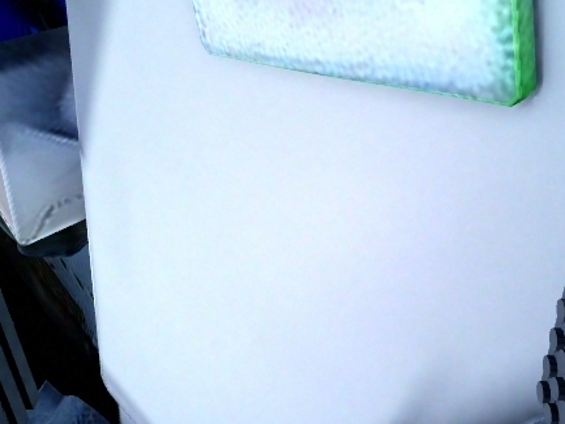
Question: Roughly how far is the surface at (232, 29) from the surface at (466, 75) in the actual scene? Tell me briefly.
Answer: Around 15.7cm, point to point.

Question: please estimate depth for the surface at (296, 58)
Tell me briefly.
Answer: That's 34.1cm.

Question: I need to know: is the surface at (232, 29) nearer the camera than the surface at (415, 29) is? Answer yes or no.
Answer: no

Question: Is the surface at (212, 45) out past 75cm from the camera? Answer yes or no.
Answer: no

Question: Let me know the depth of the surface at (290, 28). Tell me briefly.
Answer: The depth is 33.5cm.

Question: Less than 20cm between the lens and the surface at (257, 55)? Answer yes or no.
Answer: no

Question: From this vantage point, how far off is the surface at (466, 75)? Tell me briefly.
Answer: 26.6cm, roughly.

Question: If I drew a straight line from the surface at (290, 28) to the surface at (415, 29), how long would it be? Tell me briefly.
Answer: approx 8.2cm

